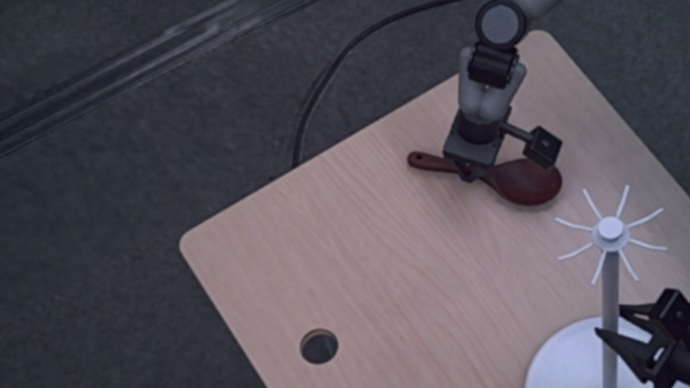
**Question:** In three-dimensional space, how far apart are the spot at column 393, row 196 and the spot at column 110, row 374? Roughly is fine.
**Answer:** 3 feet

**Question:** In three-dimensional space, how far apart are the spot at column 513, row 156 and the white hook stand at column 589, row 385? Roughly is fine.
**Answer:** 1 foot

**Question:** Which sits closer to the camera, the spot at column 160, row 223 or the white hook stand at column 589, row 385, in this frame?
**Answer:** The white hook stand at column 589, row 385

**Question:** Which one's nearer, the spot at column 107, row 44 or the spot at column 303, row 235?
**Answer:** The spot at column 303, row 235

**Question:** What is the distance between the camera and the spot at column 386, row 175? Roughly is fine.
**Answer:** 8 feet

